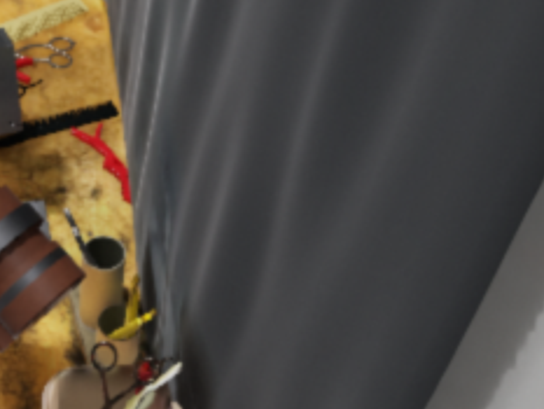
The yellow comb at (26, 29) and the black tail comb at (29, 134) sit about 7 in from each other.
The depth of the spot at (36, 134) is 47 in.
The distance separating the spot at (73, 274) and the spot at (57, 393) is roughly 11 in.
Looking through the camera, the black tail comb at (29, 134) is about 47 in away.
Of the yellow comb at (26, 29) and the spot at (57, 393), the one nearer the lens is the spot at (57, 393).
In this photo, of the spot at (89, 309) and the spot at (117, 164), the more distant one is the spot at (117, 164).
